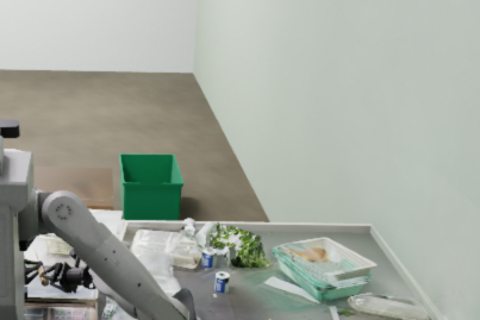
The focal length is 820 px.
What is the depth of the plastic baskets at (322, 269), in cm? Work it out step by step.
Physical size ≈ 36.3 cm
Endpoints: (278, 245), (360, 289)
Apparent size = √((360 − 278)² + (289 − 245)²) = 93 px
Depth = focal length × physical size ÷ apparent size = 820 × 36.3 ÷ 93 = 320.1 cm
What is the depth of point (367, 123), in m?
3.825
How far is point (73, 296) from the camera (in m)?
2.927
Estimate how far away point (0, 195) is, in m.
2.001
